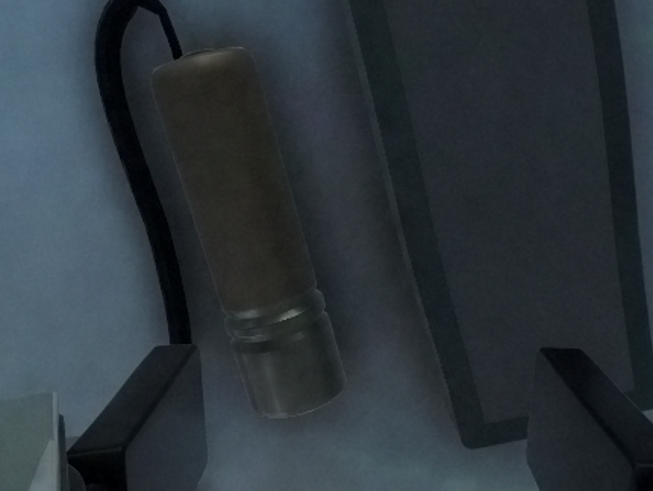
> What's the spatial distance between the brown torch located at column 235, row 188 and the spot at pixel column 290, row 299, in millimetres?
29 millimetres
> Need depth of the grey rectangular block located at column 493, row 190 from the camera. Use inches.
5.7 inches
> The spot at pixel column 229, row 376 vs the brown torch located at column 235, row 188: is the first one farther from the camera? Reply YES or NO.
YES
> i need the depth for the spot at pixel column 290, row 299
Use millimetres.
157 millimetres
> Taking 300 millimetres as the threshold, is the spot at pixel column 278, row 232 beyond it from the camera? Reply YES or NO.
NO
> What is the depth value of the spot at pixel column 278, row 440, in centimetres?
19.1 centimetres
